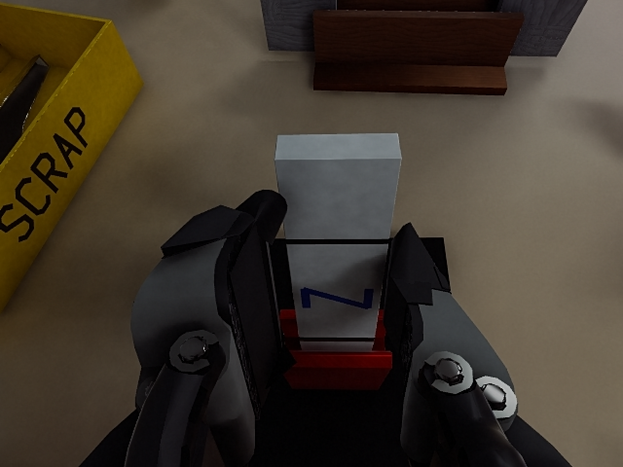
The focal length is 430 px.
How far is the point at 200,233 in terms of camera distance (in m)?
0.09

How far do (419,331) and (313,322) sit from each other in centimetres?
5.9

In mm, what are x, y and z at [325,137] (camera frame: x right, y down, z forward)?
(3, -22, 100)

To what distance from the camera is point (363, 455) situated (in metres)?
0.21

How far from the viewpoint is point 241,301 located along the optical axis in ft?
0.31

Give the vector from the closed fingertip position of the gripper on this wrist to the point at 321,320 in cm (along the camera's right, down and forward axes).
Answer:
(-0.4, 2.6, 1.8)

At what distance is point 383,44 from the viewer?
33.4 centimetres

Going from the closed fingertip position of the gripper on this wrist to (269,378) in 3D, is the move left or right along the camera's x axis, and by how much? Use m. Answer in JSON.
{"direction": "left", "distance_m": 0.020}

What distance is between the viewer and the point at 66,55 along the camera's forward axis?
0.36m

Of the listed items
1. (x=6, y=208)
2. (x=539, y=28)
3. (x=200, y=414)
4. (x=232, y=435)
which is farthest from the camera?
(x=539, y=28)

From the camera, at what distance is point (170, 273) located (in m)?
0.09

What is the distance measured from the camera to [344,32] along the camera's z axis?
1.075 feet

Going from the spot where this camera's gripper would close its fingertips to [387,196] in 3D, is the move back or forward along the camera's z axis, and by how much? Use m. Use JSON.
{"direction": "back", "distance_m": 0.029}

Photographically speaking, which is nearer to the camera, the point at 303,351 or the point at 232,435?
the point at 232,435

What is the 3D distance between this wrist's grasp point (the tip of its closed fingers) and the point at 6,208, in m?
0.23

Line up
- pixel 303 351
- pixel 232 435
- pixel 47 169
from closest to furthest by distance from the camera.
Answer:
pixel 232 435
pixel 303 351
pixel 47 169

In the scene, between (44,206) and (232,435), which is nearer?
(232,435)

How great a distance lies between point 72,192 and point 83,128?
0.151ft

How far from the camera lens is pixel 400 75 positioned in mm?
344

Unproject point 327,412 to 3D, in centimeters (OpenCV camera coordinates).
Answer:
(0.8, 8.9, 21.6)

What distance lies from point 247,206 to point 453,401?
0.06 m

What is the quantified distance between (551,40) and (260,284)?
33.9cm

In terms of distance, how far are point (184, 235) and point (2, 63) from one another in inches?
15.80

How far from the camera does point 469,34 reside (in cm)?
31.9

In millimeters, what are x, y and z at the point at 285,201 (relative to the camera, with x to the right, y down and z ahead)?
(-6, -7, 103)

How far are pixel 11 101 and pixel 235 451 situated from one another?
0.38 meters
